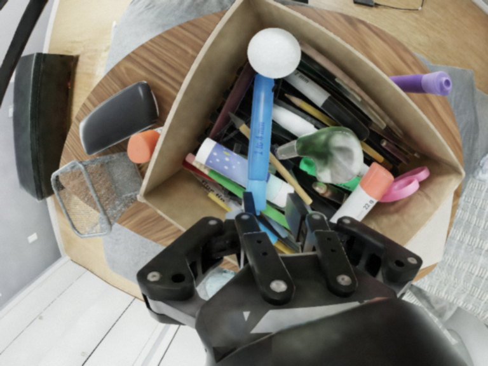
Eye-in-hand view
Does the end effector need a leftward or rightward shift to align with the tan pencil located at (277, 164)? right
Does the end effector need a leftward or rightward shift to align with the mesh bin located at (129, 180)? left
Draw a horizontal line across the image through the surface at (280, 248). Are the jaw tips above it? yes
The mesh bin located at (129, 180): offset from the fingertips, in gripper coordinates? left: 192 mm, down: 33 mm and forward: 156 mm
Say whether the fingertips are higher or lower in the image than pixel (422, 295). higher
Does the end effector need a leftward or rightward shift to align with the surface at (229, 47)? left
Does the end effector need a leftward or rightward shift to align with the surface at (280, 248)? right
